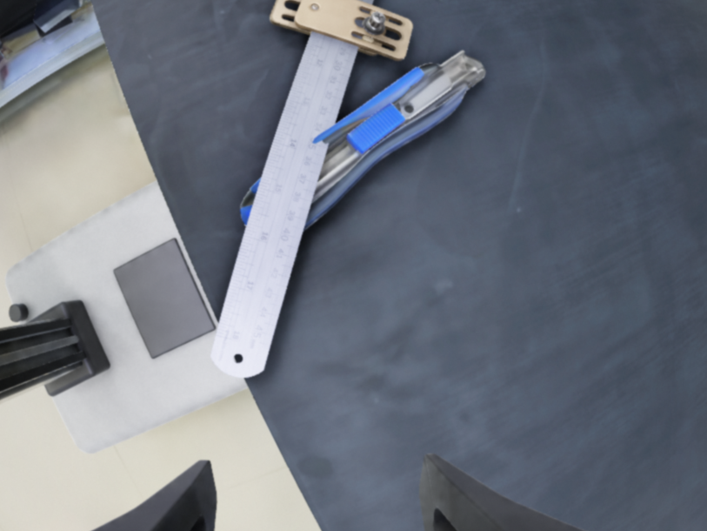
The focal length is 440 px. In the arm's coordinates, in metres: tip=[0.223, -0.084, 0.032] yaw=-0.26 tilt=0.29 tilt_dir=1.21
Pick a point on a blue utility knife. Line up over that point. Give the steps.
Blue utility knife: at (401, 126)
Where the gripper would land: (305, 373)
Gap right in the picture ≈ 0.055 m
Gap up in the picture ≈ 0.134 m
Picture right, in the arm's axes = (cos(yaw), sin(yaw)) = (cos(-0.26), sin(-0.26)) = (0.966, -0.257)
Picture up, in the arm's axes = (-sin(yaw), cos(yaw)) = (0.257, 0.966)
Move = gap right × picture right + gap up × picture up = 0.055 × (0.966, -0.257) + 0.134 × (0.257, 0.966) = (0.088, 0.115) m
Goal = tip + move = (0.223, -0.084) + (0.088, 0.115) = (0.311, 0.031) m
Distance to move = √(0.088² + 0.115²) = 0.145 m
Lined up already (within 0.02 m)? 0.145 ≥ 0.02, so no
